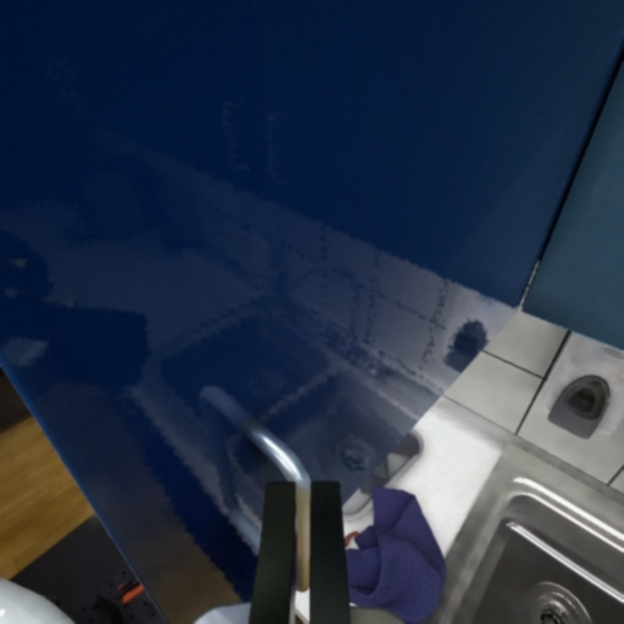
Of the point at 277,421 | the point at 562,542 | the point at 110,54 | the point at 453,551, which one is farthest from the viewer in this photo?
the point at 562,542

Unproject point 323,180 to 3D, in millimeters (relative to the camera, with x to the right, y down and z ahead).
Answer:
(3, -39, 117)

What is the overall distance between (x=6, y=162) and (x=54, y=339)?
34 mm

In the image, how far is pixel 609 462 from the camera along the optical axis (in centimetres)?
86.2

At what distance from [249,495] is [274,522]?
89 mm

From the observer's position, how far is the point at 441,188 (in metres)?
0.18

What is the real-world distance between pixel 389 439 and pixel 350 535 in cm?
62.0

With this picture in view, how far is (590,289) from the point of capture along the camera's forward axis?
1.302ft

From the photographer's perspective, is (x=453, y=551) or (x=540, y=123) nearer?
(x=540, y=123)

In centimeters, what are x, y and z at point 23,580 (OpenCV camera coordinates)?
(-55.8, 52.0, 76.8)

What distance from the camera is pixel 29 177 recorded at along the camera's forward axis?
0.07 metres

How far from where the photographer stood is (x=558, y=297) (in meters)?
0.42

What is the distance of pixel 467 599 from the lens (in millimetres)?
815

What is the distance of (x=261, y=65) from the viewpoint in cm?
8.7

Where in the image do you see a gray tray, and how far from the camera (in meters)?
[396,462], 0.932 meters

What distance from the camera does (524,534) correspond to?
92.3 centimetres

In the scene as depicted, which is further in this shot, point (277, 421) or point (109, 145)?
point (277, 421)

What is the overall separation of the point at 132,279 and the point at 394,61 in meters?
0.10
